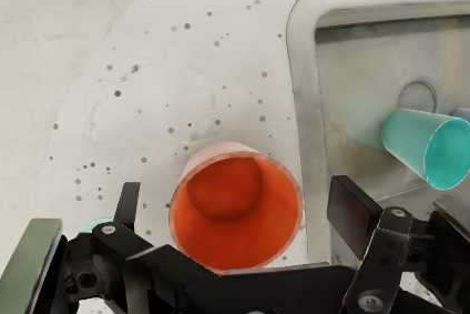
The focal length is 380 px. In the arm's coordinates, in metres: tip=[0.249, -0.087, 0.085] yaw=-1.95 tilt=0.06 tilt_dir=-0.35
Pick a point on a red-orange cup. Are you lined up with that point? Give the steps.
Red-orange cup: at (216, 226)
Where the gripper would land: (228, 169)
Error right in the image: about -0.007 m
Error up in the image: about -0.029 m
Image right, in the arm's axes = (cos(yaw), sin(yaw)) = (cos(-1.95), sin(-1.95)) = (-0.370, -0.929)
Image up, in the arm's axes = (-sin(yaw), cos(yaw)) = (0.929, -0.370)
Move = error right * image right + error up * image up = -0.007 * (-0.370, -0.929) + (-0.029) * (0.929, -0.370) = (-0.024, 0.017) m
Goal = tip + move = (0.249, -0.087) + (-0.024, 0.017) = (0.225, -0.070) m
Length of the move = sqrt((-0.024)^2 + 0.017^2) = 0.029 m
Lined up (within 0.02 m)? 0.029 >= 0.02, so no
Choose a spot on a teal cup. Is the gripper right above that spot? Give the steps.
Teal cup: at (429, 138)
Where the gripper would land: (228, 169)
Error right in the image: about 0.127 m
Error up in the image: about 0.012 m
Image right, in the arm's axes = (cos(yaw), sin(yaw)) = (cos(-1.95), sin(-1.95)) = (-0.370, -0.929)
Image up, in the arm's axes = (-sin(yaw), cos(yaw)) = (0.929, -0.370)
Move = error right * image right + error up * image up = 0.127 * (-0.370, -0.929) + 0.012 * (0.929, -0.370) = (-0.036, -0.122) m
Goal = tip + move = (0.249, -0.087) + (-0.036, -0.122) = (0.213, -0.209) m
Length of the move = sqrt((-0.036)^2 + (-0.122)^2) = 0.127 m
Lined up (within 0.02 m)? 0.127 >= 0.02, so no
